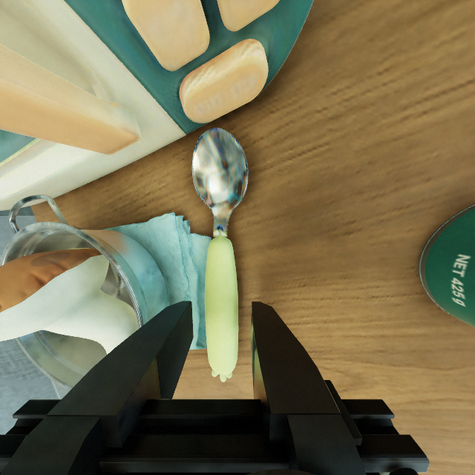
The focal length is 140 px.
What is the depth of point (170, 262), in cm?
9.1
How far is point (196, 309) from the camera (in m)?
0.093
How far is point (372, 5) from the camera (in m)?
0.060
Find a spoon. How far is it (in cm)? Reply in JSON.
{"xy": [224, 182], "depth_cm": 7.5}
